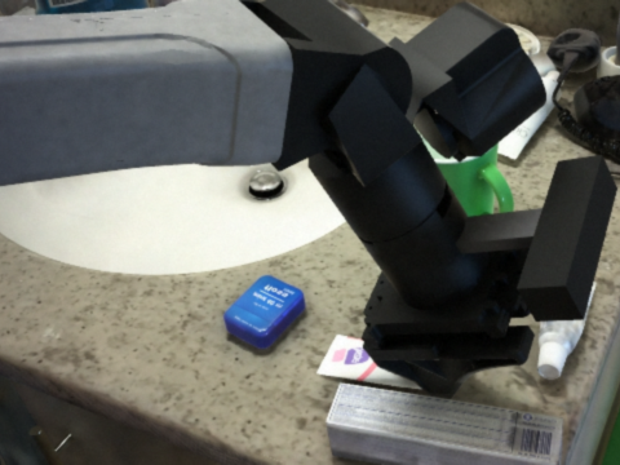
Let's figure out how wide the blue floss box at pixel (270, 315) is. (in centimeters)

5.3 cm

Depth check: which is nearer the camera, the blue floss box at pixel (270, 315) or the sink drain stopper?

the blue floss box

